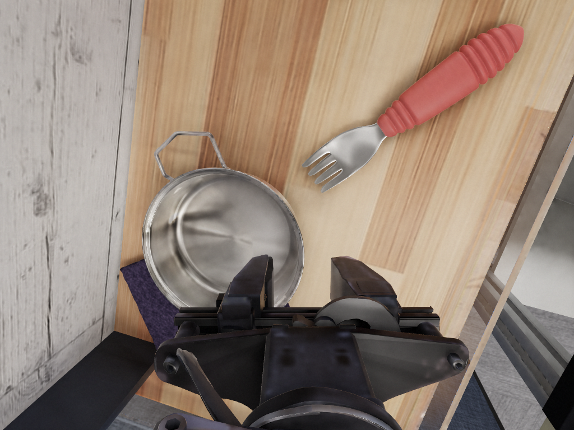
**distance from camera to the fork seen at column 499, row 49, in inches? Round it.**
7 in

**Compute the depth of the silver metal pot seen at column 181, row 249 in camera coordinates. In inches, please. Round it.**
10 in

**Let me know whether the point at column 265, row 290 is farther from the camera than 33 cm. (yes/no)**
no

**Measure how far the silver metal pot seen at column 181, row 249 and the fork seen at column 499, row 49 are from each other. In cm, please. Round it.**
23 cm

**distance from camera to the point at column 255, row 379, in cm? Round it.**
11 cm

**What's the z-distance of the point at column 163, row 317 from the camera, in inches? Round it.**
10 in

